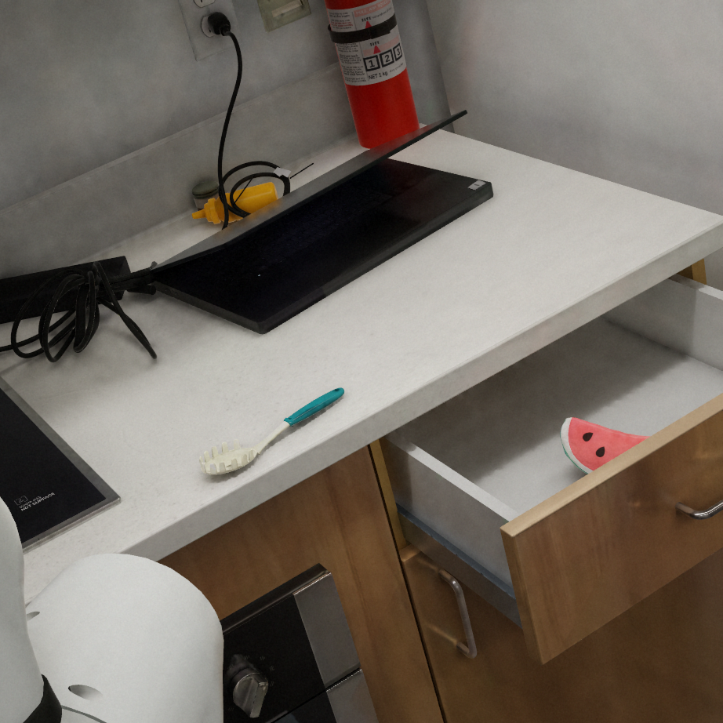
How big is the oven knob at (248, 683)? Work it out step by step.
Real size: about 4.0 cm
Endpoints: (241, 708), (254, 668)
Size in the image = sqrt((254 - 241)^2 + (708 - 668)^2) = 42 px
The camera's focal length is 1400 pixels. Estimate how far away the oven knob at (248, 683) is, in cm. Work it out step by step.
Distance = focal length * real size / size in the image = 1400 * 4.0 / 42 = 133.3 cm
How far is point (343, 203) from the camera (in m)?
1.695
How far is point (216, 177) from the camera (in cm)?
183.5
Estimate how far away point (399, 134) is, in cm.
184.8
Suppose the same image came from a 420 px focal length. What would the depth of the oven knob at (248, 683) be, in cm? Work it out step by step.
Distance = focal length * real size / size in the image = 420 * 4.0 / 42 = 40.0 cm
